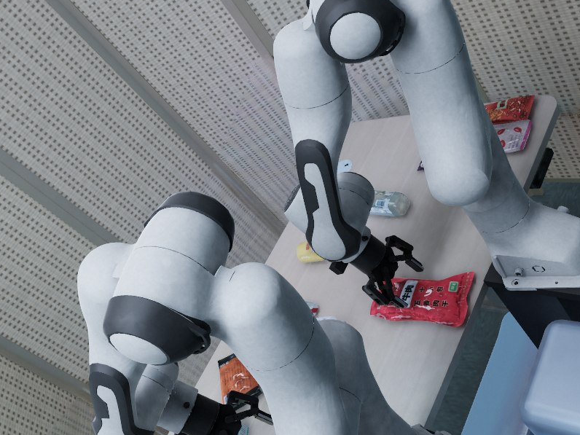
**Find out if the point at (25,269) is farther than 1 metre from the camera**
Yes.

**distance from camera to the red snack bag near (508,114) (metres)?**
Approximately 1.54 metres.

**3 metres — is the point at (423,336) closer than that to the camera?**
Yes.

